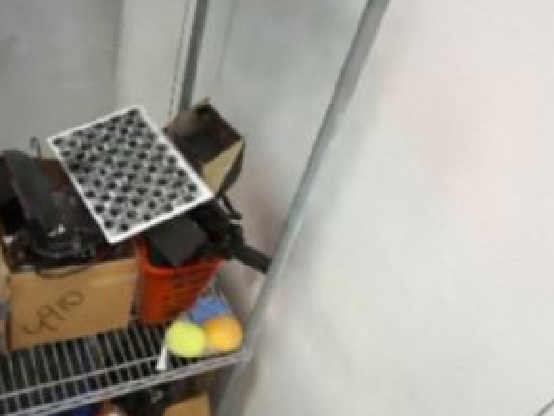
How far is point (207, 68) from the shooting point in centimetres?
137.7

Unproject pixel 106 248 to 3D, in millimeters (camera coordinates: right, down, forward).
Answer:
(-319, 75, 1102)

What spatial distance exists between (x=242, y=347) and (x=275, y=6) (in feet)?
2.202

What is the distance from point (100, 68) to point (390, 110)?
50.96 inches

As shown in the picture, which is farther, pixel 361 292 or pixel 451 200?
pixel 361 292

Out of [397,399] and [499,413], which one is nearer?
[499,413]

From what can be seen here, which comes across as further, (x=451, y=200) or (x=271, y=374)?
(x=271, y=374)

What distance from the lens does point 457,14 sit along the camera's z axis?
29.95 inches

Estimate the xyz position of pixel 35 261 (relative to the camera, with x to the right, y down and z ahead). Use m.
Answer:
(-0.429, 0.095, 1.044)

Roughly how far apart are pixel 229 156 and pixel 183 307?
1.058 feet

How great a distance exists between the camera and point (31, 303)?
1022 mm

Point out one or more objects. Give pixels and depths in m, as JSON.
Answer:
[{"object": "checkered calibration board", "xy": [131, 154], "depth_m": 1.114}, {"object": "black equipment", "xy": [16, 217], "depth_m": 1.009}]

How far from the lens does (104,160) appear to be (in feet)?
3.615

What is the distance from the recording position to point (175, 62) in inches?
60.27

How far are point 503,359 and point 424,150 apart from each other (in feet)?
0.971

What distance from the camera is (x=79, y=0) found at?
5.675 feet

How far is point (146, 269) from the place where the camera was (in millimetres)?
1054

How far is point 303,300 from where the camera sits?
1174mm
